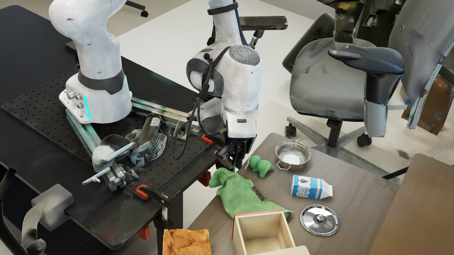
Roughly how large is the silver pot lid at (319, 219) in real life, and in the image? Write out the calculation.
True span ≈ 9.8 cm
Edge pixels: (301, 211), (338, 229)
Apparent span = √((338 - 301)² + (229 - 211)²) = 41 px
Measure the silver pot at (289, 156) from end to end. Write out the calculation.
True span ≈ 10.0 cm
Edge pixels: (275, 156), (310, 153)
Apparent span = √((310 - 275)² + (156 - 153)²) = 35 px
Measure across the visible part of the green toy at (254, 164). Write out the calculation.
True span ≈ 6.1 cm
Edge pixels: (247, 160), (267, 171)
Apparent span = √((267 - 247)² + (171 - 160)²) = 23 px
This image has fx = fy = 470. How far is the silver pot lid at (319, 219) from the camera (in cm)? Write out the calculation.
Distance = focal length · true span / apparent span = 470 · 9.8 / 41 = 112.3 cm
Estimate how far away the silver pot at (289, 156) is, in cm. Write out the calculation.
Distance = focal length · true span / apparent span = 470 · 10.0 / 35 = 134.3 cm
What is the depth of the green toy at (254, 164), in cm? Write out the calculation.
Distance = focal length · true span / apparent span = 470 · 6.1 / 23 = 124.7 cm
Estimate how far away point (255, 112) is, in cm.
109.1
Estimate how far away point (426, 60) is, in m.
1.815
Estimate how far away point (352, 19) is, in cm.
210.1
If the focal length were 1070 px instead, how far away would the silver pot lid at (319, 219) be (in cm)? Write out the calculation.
Distance = focal length · true span / apparent span = 1070 · 9.8 / 41 = 255.8 cm
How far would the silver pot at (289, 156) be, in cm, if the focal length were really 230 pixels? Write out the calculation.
Distance = focal length · true span / apparent span = 230 · 10.0 / 35 = 65.7 cm
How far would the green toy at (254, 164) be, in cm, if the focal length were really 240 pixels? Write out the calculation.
Distance = focal length · true span / apparent span = 240 · 6.1 / 23 = 63.7 cm
